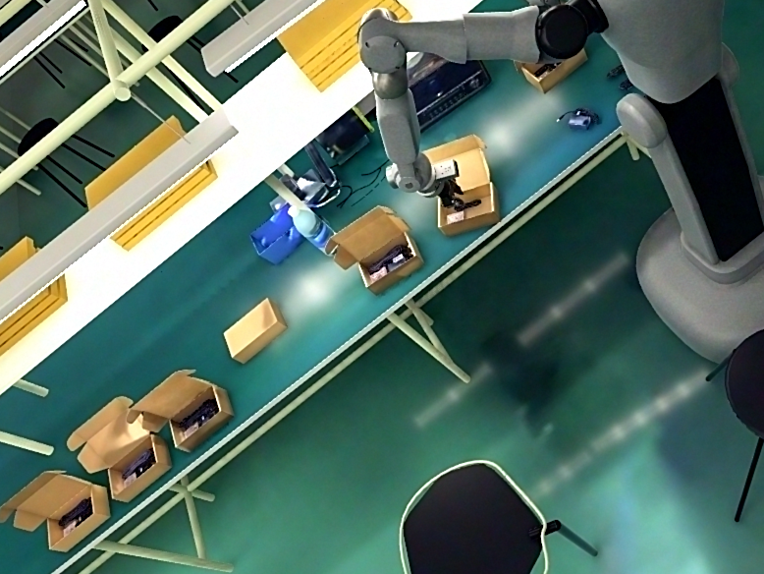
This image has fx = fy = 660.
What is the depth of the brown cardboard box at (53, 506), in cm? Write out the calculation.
True size: about 22.9 cm
Edges: (32, 480), (81, 540)
Apparent size = sqrt((81 - 32)^2 + (540 - 480)^2) = 77 px
Depth = focal length * true size / apparent size = 660 * 22.9 / 77 = 196.3 cm
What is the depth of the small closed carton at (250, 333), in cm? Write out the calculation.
True size: about 18.5 cm
Edges: (229, 351), (280, 310)
Apparent size = sqrt((280 - 229)^2 + (351 - 310)^2) = 65 px
Depth = focal length * true size / apparent size = 660 * 18.5 / 65 = 187.8 cm
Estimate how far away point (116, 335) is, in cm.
229.4
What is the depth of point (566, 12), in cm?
124.9
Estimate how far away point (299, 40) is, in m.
1.794
